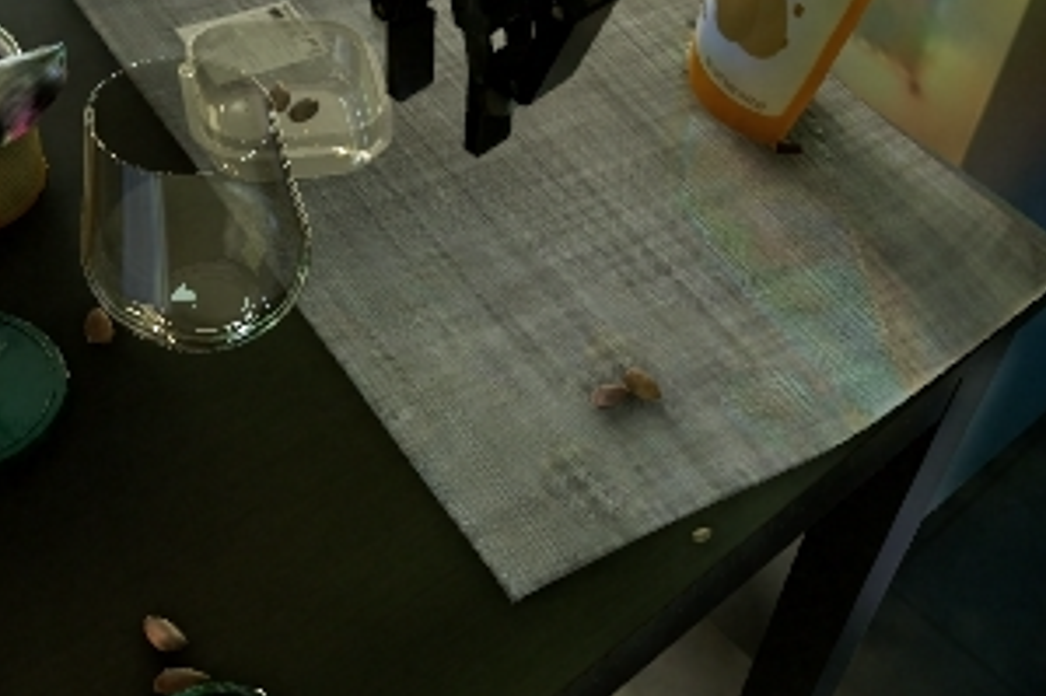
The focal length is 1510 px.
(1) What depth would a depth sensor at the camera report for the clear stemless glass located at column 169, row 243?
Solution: 56.9 cm
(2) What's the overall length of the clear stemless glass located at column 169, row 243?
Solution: 11.6 cm
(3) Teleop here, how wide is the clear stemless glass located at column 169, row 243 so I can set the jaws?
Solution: 8.0 cm
